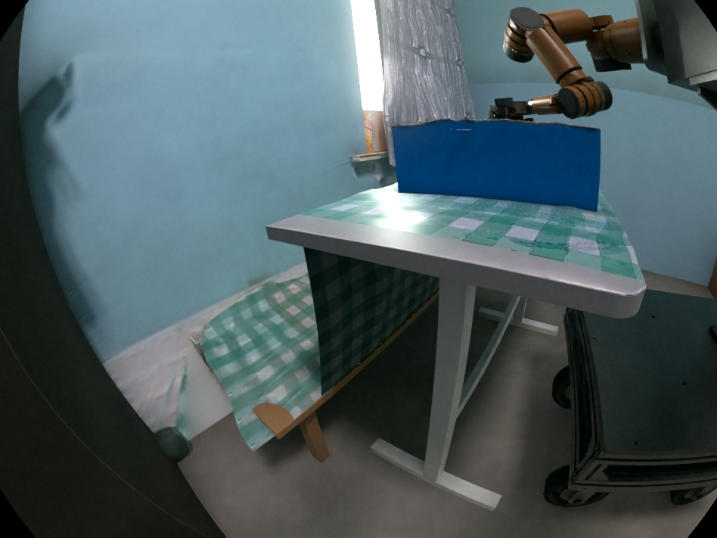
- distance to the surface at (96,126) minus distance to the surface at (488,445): -10 inches
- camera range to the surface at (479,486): 22 inches
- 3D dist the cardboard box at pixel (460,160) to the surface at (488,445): 30 inches
